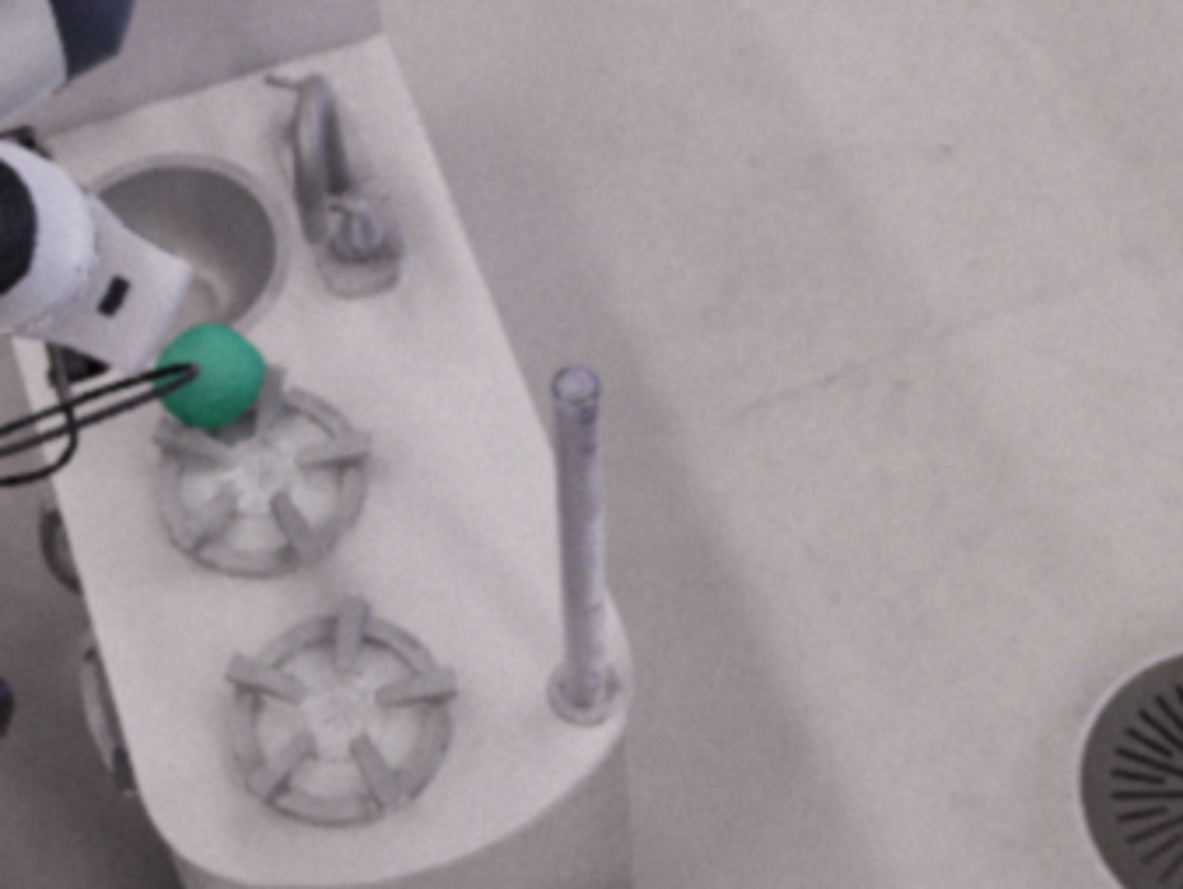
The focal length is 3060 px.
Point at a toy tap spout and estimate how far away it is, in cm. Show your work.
Location: (309, 159)
Edges: (323, 77), (323, 245)
Size in pixels = 245 - 77 = 168 px
Real size ≈ 10.4 cm
Distance = focal length × real size / size in pixels = 3060 × 10.4 / 168 = 189.4 cm
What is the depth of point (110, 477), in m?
1.919
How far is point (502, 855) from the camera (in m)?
2.028
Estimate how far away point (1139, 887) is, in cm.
217.7
